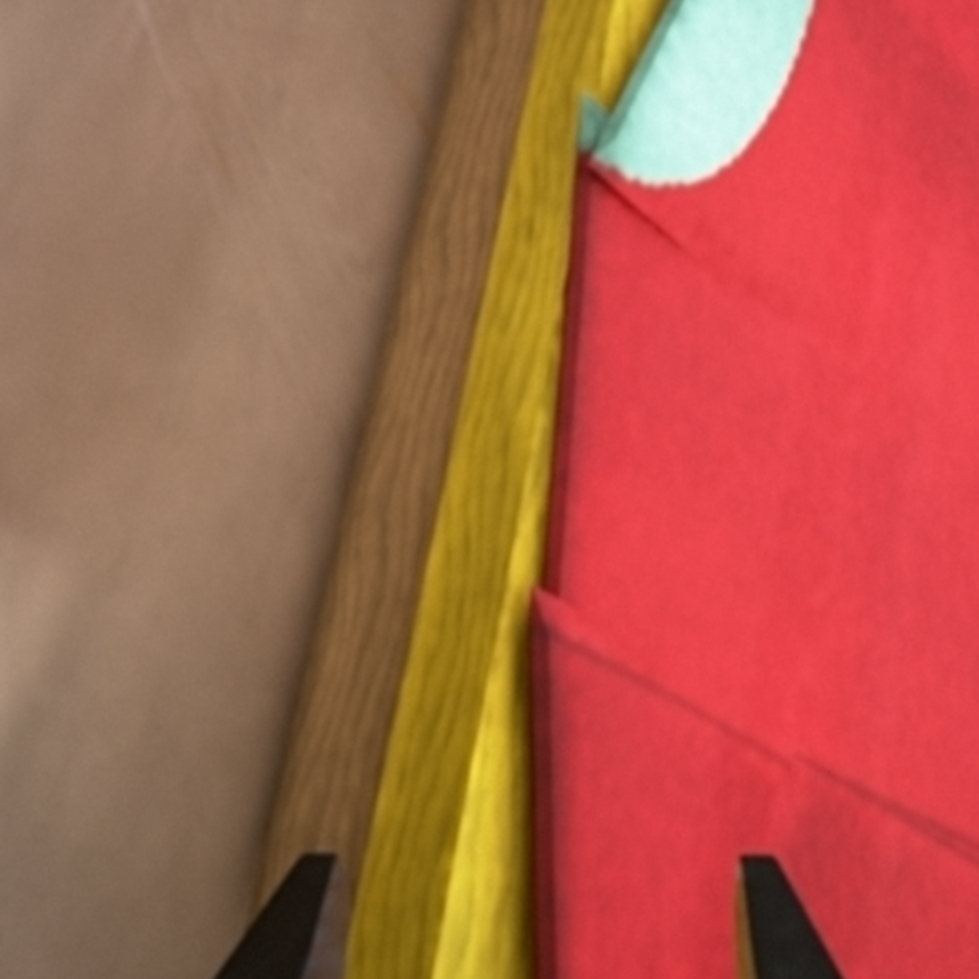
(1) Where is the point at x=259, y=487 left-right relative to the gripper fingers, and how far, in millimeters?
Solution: Should be 61 mm to the left.
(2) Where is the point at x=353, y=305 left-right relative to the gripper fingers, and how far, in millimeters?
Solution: Should be 47 mm to the left.
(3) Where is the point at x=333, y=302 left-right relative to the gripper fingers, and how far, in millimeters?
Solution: Should be 51 mm to the left.
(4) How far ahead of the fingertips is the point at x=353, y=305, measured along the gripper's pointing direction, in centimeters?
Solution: Around 15.6 cm to go.
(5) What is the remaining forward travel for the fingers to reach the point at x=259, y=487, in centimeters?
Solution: Looks like 11.4 cm.
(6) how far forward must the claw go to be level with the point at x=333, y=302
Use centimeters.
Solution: About 15.3 cm along the axis.
